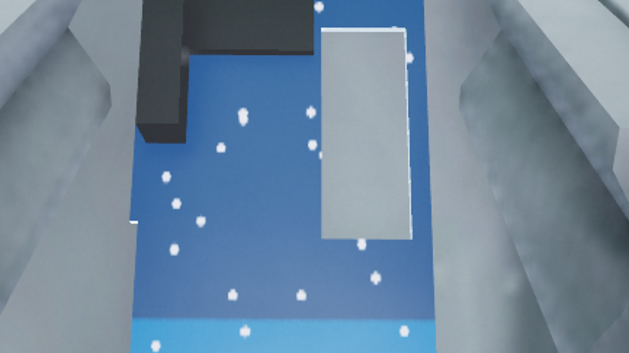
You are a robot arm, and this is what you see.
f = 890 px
Prompt: Tell me the distance from the viewpoint to the blue circuit board at 222,153.
[a] 55 millimeters
[b] 111 millimeters
Response: b

Prompt: Tell which is farther away: the spot at pixel 602,288 or the spot at pixel 285,147.
[a] the spot at pixel 602,288
[b] the spot at pixel 285,147
Response: b

Prompt: Estimate how far from the lens the spot at pixel 286,0 is.
[a] 212 millimeters
[b] 114 millimeters
Response: b

Prompt: how far away is the spot at pixel 593,134 from the camera in this shot
[a] 156 millimeters
[b] 61 millimeters
[c] 38 millimeters
[d] 98 millimeters
Response: b

Prompt: Figure out whether the spot at pixel 195,125 or the spot at pixel 587,304 is nearer the camera.
[a] the spot at pixel 587,304
[b] the spot at pixel 195,125
Response: a

Prompt: Measure the straight-line distance from the spot at pixel 593,134 to the blue circuit board at 222,153.
[a] 30 millimeters
[b] 58 millimeters
Response: b

Prompt: From where this photo was taken, how far away is the spot at pixel 329,221?
[a] 112 millimeters
[b] 235 millimeters
Response: a

Prompt: how far is the spot at pixel 285,147 from the spot at pixel 195,125 in real life
Response: 12 millimeters

